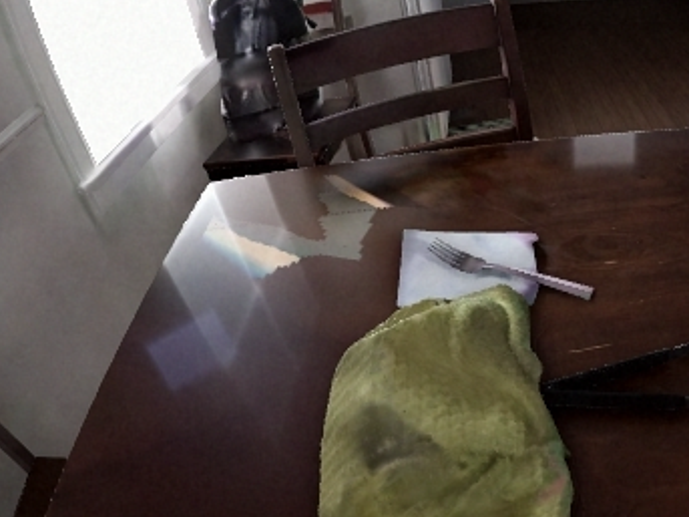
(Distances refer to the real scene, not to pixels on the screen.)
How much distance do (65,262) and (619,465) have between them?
1.281m

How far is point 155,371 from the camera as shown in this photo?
641mm

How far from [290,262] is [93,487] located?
1.221 ft

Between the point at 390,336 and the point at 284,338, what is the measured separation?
193 millimetres

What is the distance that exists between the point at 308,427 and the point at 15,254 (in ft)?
3.093

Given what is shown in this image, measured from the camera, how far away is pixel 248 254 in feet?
2.548

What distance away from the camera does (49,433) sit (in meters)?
1.159

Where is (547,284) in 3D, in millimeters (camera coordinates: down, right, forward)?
(29, 217, 576)

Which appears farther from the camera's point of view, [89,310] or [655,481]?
[89,310]

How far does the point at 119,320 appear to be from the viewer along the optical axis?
1.471 m

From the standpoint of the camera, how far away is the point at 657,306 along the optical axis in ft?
1.691

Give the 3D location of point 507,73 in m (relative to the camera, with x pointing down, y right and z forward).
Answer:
(-0.324, 0.276, 0.915)

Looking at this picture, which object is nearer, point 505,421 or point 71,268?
point 505,421

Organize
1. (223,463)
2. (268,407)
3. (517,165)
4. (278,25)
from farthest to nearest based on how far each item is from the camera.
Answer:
1. (278,25)
2. (517,165)
3. (268,407)
4. (223,463)

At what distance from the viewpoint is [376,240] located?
72.6 centimetres

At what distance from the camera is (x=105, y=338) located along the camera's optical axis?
4.612ft

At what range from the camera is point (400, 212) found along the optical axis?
0.762 metres

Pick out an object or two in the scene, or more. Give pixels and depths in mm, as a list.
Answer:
- olive green cloth (463, 495): 408 mm
- fork (471, 262): 639 mm
- paper napkin (418, 282): 638 mm
